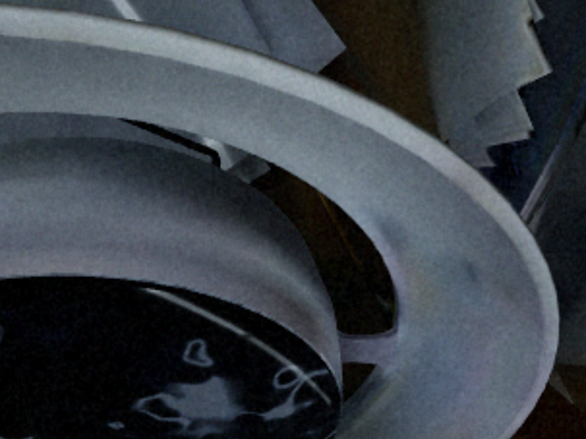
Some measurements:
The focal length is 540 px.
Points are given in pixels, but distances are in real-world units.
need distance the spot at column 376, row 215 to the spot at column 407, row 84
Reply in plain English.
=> The spot at column 407, row 84 lies at a distance from the spot at column 376, row 215 of about 192 millimetres.
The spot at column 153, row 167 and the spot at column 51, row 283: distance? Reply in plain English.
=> distance from the spot at column 153, row 167 to the spot at column 51, row 283 is roughly 24 millimetres
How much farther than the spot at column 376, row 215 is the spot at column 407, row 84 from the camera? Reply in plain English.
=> The spot at column 407, row 84 is more remote from the camera than the spot at column 376, row 215 by 178 millimetres.
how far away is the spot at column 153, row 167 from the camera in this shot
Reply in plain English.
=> In camera coordinates, the spot at column 153, row 167 has a depth of 76 millimetres.
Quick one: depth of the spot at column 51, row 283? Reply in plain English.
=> The distance from the camera to the spot at column 51, row 283 is 58 millimetres.
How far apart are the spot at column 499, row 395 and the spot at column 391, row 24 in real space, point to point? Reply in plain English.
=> The distance separating the spot at column 499, row 395 and the spot at column 391, row 24 is roughly 184 millimetres.
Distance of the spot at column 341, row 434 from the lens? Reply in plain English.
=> From where the picture was taken, the spot at column 341, row 434 is about 127 millimetres away.
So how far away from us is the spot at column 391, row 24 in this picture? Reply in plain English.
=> The depth of the spot at column 391, row 24 is 240 millimetres.
